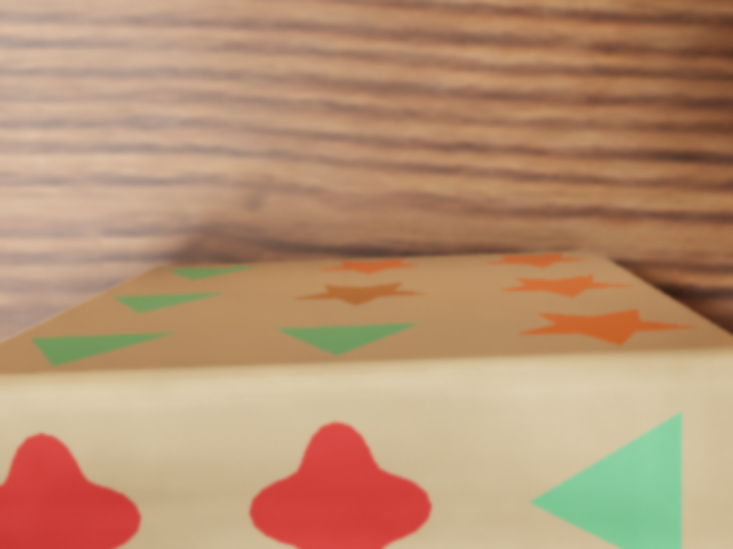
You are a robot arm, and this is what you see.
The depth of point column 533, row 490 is 51 mm.
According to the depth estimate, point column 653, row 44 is 96 mm from the camera.
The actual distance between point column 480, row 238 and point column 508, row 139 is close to 11 mm.
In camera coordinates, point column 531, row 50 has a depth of 96 mm.
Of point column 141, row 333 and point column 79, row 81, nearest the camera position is point column 141, row 333.
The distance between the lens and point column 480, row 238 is 100 mm.
